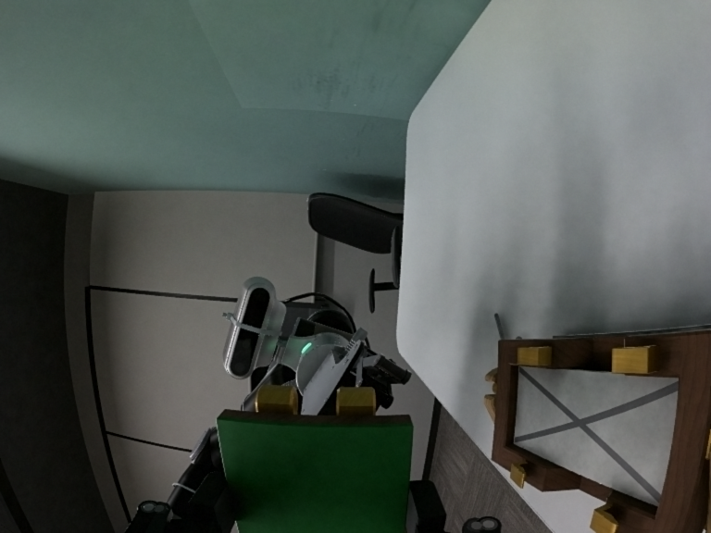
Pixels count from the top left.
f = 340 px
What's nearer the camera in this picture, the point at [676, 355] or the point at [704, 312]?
the point at [676, 355]
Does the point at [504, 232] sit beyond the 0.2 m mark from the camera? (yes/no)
yes
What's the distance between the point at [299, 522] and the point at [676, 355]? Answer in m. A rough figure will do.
0.14 m
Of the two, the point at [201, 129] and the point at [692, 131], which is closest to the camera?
the point at [692, 131]
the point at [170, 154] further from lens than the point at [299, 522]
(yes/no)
yes
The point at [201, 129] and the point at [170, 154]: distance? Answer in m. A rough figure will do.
0.38 m
